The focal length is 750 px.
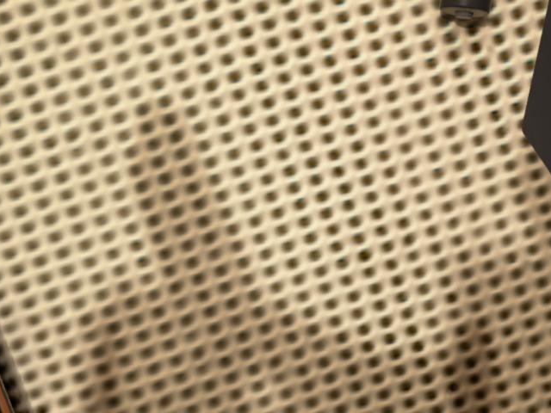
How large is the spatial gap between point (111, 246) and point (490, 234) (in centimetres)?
8.5

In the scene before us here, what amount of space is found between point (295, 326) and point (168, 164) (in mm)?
46

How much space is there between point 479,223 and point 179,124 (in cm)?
7.1

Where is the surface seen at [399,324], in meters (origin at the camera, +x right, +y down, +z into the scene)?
(0.028, 0.027, 0.171)

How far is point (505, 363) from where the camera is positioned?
0.569 feet

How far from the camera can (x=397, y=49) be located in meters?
0.165

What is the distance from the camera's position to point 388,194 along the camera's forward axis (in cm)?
16.8

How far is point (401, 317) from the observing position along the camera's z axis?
171 millimetres

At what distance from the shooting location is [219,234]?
167mm

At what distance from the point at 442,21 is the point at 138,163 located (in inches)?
2.90

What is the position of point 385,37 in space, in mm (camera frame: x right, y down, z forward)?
(24, -37, 165)

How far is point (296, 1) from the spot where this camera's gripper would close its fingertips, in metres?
0.055

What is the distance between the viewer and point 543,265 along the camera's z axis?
17.2 centimetres

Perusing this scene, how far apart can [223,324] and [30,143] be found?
0.058 meters

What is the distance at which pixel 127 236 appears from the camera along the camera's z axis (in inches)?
6.51

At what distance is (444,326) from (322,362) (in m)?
0.029

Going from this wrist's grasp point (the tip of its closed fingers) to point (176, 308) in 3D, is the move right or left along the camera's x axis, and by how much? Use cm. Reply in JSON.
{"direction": "left", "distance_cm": 2.0}

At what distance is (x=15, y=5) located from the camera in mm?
159

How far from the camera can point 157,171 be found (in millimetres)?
164

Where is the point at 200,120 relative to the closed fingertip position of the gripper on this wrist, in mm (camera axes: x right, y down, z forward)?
(-14, 7, 53)

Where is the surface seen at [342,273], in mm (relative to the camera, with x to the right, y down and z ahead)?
(15, 15, 169)
